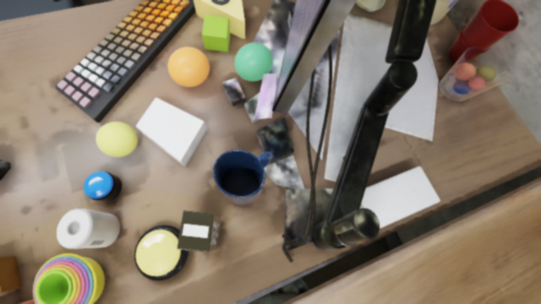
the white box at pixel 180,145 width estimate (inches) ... 3.1
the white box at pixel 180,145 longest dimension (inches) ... 4.4
